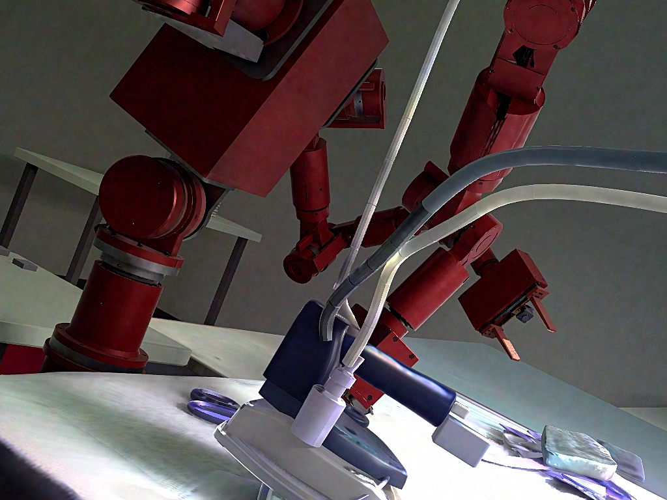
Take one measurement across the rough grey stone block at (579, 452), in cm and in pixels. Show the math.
Real span: about 11.1 cm
Edges: (541, 443), (616, 462)
Span in pixels = sqrt((616 - 541)^2 + (462 - 443)^2) = 77 px
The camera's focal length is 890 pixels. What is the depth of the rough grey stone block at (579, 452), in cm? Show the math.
Depth = focal length * real span / span in pixels = 890 * 11.1 / 77 = 128.3 cm
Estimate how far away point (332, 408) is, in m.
0.692
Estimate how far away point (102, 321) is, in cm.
118.8
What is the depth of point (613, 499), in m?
1.307
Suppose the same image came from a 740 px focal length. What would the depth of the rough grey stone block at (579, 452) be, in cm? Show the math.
Depth = focal length * real span / span in pixels = 740 * 11.1 / 77 = 106.7 cm
